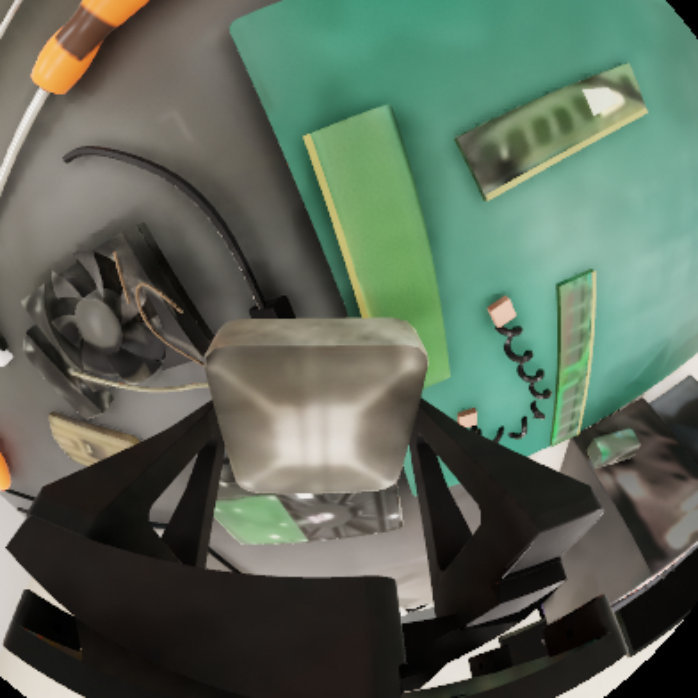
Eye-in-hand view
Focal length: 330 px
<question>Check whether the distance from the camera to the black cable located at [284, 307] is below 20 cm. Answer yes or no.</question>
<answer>yes</answer>
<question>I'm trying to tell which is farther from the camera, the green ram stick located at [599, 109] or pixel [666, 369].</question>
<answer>pixel [666, 369]</answer>
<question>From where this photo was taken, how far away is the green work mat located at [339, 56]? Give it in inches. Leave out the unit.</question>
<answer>3.5</answer>
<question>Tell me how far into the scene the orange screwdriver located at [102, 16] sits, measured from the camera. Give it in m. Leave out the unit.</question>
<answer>0.053</answer>
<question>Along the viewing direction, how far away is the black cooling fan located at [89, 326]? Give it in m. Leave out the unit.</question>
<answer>0.133</answer>
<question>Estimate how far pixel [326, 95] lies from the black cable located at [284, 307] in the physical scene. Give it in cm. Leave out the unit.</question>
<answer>9.5</answer>
